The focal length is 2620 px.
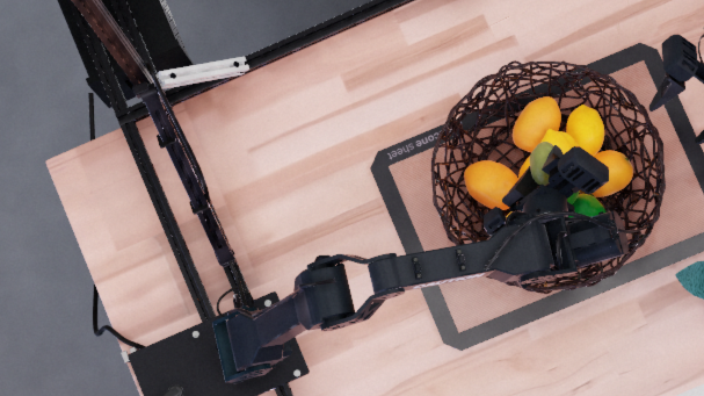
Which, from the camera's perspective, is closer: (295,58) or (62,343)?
(295,58)

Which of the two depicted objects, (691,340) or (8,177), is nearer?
(691,340)

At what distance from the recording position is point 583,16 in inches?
142.44

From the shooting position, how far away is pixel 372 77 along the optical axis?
3.630 m

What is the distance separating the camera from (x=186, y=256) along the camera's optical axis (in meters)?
3.591

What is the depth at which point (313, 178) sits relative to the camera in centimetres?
361.4

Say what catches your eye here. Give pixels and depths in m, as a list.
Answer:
- dark brown wire basket [474, 103]: 3.520 m
- orange fruit [527, 129]: 3.536 m

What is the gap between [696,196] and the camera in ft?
11.682

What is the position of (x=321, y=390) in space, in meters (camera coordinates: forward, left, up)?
(3.565, 0.041, -0.262)

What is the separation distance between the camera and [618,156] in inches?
138.44

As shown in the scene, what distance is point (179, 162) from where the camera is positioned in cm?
345.9

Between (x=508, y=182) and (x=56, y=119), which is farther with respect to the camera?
(x=56, y=119)

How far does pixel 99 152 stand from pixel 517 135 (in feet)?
1.924

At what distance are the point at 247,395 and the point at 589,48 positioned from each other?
67.0 centimetres

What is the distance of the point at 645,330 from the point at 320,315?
0.565 meters

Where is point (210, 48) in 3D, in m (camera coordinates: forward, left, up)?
(4.515, 0.244, 0.258)

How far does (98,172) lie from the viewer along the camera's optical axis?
3642 millimetres

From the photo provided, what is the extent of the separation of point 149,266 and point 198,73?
0.278 m
